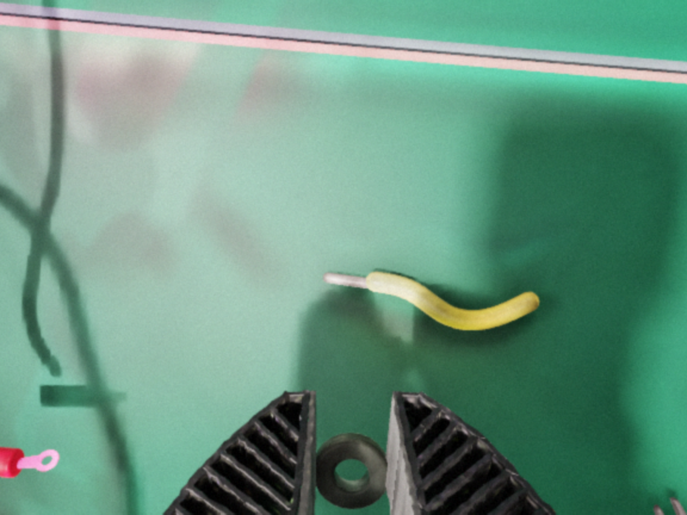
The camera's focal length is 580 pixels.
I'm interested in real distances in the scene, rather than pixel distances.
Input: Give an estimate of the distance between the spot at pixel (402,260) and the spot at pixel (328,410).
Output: 2.1 in
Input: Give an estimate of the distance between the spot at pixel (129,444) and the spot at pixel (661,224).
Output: 7.0 in
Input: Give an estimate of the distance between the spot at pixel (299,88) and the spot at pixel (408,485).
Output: 4.5 in
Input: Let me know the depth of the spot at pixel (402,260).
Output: 6.9 in
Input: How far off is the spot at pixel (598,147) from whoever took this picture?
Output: 6.8 in
